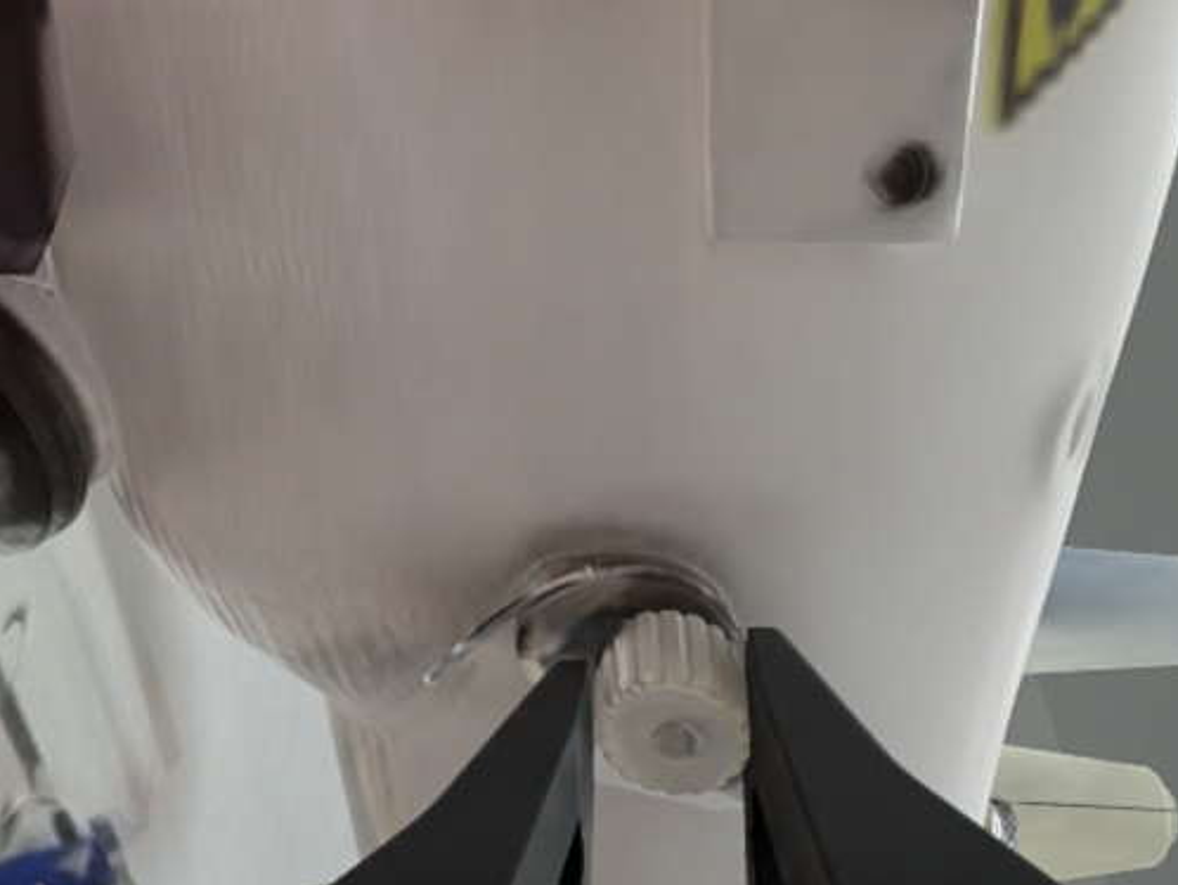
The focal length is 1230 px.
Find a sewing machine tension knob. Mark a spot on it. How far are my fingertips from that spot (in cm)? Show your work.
Where the fingertips would meet: at (667, 697), depth ≈ 11.5 cm
Sewing machine tension knob: at (663, 722), depth ≈ 10.5 cm
Forward = object depth - fingertip depth = 10.5 - 11.5 = -1.0 cm
Right of the fingertips ≈ 0.0 cm
Down from the fingertips ≈ 0.1 cm
Total distance = √(forward² + right² + down²) = √((-1.0)² + 0.0² + 0.1²) = 1.0 cm
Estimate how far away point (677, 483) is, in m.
0.12
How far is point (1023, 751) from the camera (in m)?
0.60
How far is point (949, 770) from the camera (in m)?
0.15
